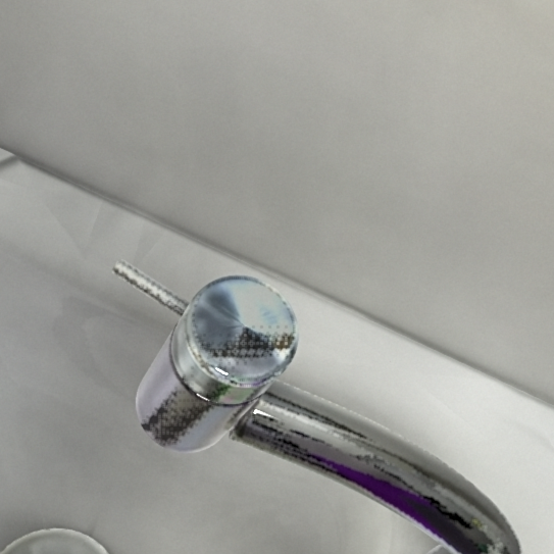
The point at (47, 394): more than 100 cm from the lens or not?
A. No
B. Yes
A.
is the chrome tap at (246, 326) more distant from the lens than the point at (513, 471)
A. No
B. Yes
A.
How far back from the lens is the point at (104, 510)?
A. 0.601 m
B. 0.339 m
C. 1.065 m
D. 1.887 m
A.
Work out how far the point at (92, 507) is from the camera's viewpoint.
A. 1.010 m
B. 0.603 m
B.
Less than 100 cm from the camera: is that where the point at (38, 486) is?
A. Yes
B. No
A.
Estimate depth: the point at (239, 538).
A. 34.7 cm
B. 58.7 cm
B.
